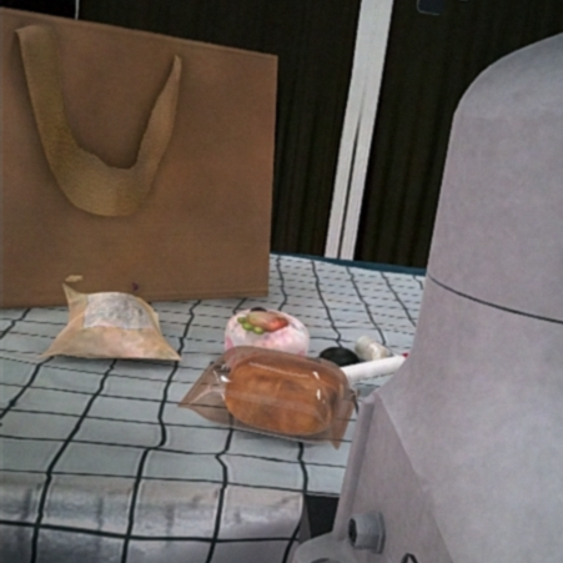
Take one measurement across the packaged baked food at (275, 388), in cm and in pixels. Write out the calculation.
Actual size: about 6.1 cm
Edge pixels: (266, 434), (284, 350)
Size in pixels = sqrt((284 - 266)^2 + (434 - 350)^2) = 86 px
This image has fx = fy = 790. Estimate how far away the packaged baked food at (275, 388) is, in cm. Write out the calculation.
Distance from the camera = focal length * actual size / size in pixels = 790 * 6.1 / 86 = 56.0 cm
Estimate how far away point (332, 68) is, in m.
1.32
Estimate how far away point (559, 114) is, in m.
0.27
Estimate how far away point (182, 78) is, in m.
0.77
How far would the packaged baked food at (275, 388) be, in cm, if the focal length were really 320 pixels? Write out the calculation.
Distance from the camera = focal length * actual size / size in pixels = 320 * 6.1 / 86 = 22.7 cm
